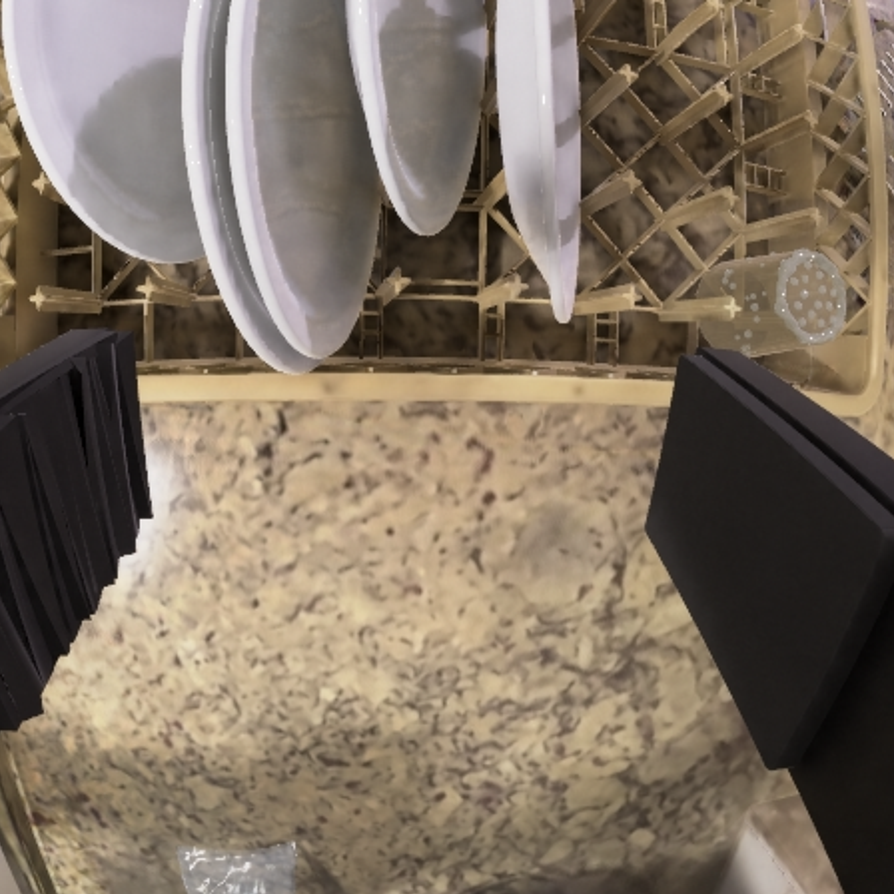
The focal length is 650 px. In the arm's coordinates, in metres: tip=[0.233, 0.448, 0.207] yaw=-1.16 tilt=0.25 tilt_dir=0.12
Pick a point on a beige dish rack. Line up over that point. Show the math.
Beige dish rack: at (16, 334)
Spot straight below the gripper: (368, 351)
Gap right in the picture ~ -0.198 m
Gap up in the picture ~ 0.014 m
Picture right, in the arm's axes = (cos(yaw), sin(yaw)) = (cos(-1.16), sin(-1.16)) = (0.399, -0.917)
Picture up, in the arm's axes = (-sin(yaw), cos(yaw)) = (0.917, 0.399)
Move = gap right * picture right + gap up * picture up = -0.198 * (0.399, -0.917) + 0.014 * (0.917, 0.399) = (-0.066, 0.187) m
Goal = tip + move = (0.233, 0.448) + (-0.066, 0.187) = (0.167, 0.635) m
Distance to move = sqrt((-0.066)**2 + 0.187**2) = 0.198 m
Lined up before the move (within 0.02 m)? 0.198 >= 0.02, so no
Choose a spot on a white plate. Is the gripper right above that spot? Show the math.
White plate: at (408, 116)
Spot straight below the gripper: (368, 351)
Gap right in the picture ~ 0.012 m
Gap up in the picture ~ 0.110 m
Picture right, in the arm's axes = (cos(yaw), sin(yaw)) = (cos(-1.16), sin(-1.16)) = (0.399, -0.917)
Picture up, in the arm's axes = (-sin(yaw), cos(yaw)) = (0.917, 0.399)
Move = gap right * picture right + gap up * picture up = 0.012 * (0.399, -0.917) + 0.110 * (0.917, 0.399) = (0.106, 0.033) m
Goal = tip + move = (0.233, 0.448) + (0.106, 0.033) = (0.339, 0.481) m
Distance to move = sqrt(0.106**2 + 0.033**2) = 0.111 m
Lined up (within 0.02 m)? 0.111 >= 0.02, so no
